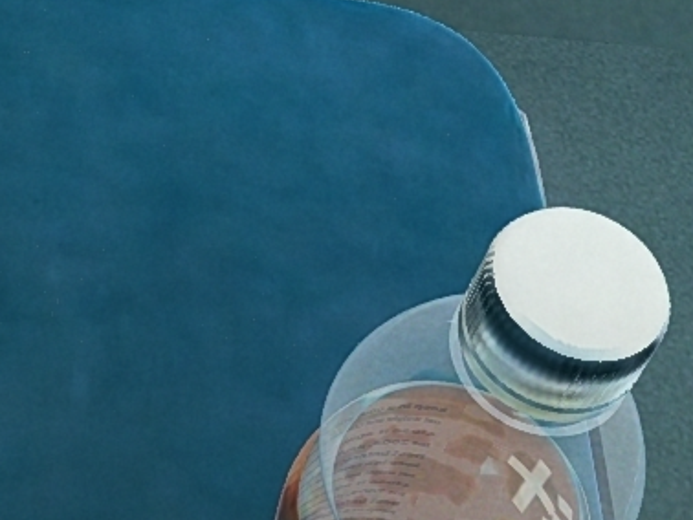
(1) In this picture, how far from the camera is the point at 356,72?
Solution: The estimated depth of the point at 356,72 from the camera is 54.2cm.
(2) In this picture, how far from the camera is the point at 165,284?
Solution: The estimated depth of the point at 165,284 from the camera is 47.8cm.
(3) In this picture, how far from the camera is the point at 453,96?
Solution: The estimated depth of the point at 453,96 from the camera is 54.5cm.
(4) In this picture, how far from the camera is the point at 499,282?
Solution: The estimated depth of the point at 499,282 from the camera is 23.6cm.
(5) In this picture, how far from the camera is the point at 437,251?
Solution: The estimated depth of the point at 437,251 from the camera is 50.5cm.
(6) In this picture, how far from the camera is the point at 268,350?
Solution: The estimated depth of the point at 268,350 from the camera is 47.2cm.
